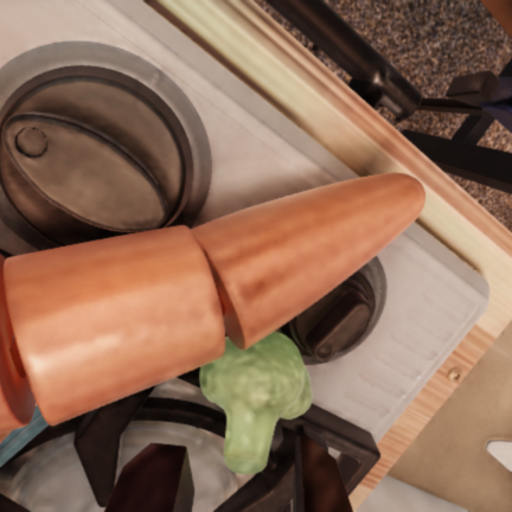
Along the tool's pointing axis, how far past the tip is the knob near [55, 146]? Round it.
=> The knob near [55, 146]: 0.03 m.
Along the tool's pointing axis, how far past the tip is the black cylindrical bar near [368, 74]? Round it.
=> The black cylindrical bar near [368, 74]: 0.13 m.
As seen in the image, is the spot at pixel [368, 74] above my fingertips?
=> Yes.
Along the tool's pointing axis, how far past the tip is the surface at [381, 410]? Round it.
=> The surface at [381, 410]: 0.05 m.
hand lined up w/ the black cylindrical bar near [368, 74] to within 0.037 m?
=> no
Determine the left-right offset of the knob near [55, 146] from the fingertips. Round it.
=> My estimate is 0.04 m to the left.
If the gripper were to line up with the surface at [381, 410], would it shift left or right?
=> Right.
